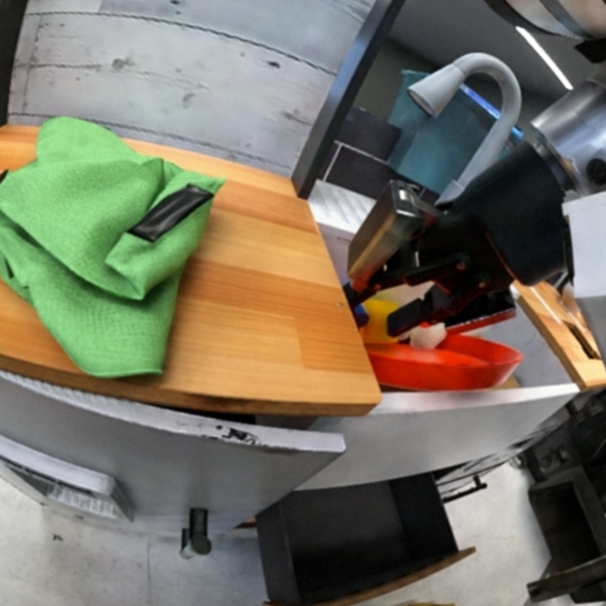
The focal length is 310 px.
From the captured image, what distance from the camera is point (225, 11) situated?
7.06 inches

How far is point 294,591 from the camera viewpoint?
0.23 metres

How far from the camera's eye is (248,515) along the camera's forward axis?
219 mm

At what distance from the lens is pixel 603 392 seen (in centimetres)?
12.4

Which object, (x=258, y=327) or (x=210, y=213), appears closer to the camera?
(x=258, y=327)

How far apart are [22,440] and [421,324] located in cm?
29.6

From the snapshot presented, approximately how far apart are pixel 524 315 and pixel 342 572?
451 millimetres

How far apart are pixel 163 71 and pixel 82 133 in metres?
0.09

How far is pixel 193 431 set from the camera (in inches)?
4.11

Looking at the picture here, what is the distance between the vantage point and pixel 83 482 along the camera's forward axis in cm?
13.2

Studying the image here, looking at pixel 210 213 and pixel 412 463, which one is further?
pixel 412 463

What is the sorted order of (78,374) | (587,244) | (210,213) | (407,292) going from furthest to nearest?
(407,292)
(210,213)
(78,374)
(587,244)

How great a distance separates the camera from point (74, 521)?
37.0 centimetres

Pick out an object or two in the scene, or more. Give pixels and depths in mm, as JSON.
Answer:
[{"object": "gray faucet", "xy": [446, 79], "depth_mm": 210}, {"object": "gray cabinet door", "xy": [84, 474], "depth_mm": 136}, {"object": "green towel", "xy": [142, 223], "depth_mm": 109}]

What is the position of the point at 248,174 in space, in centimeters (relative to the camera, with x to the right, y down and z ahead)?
(-5.1, -11.8, 26.8)

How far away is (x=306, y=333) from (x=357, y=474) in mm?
160

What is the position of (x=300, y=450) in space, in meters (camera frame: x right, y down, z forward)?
(-0.001, 0.060, 0.117)

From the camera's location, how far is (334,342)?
5.84 inches
